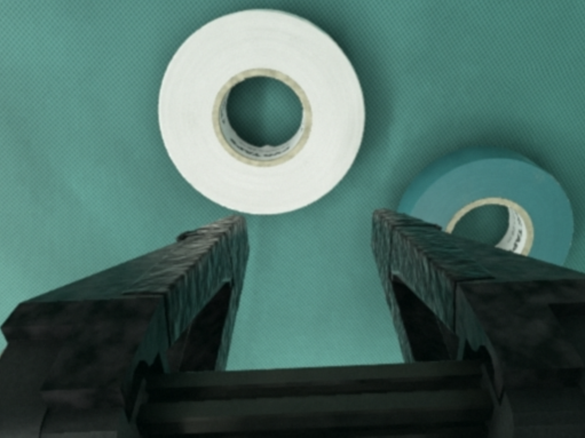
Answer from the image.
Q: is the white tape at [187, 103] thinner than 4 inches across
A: yes
